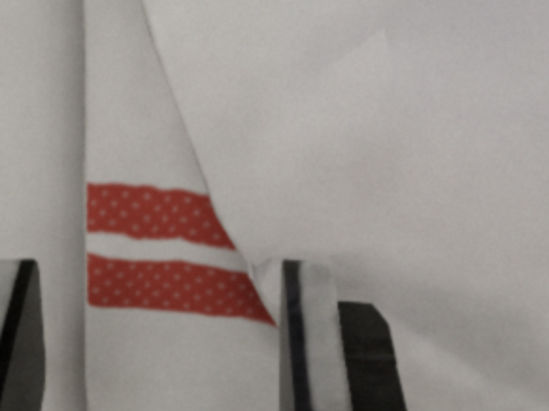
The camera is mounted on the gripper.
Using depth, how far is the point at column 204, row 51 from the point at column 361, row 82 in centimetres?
Approx. 2.6 centimetres.
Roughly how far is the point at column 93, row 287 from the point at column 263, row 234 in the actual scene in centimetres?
Approx. 3.2 centimetres.
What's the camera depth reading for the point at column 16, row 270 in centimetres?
Approx. 15.7 centimetres.
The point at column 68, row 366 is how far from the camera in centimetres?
Approx. 23.2 centimetres.
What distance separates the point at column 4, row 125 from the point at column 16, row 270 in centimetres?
Approx. 5.8 centimetres.
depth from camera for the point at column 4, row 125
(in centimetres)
Approx. 20.9 centimetres.
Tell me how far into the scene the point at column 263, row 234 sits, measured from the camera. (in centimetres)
Approx. 20.9 centimetres.
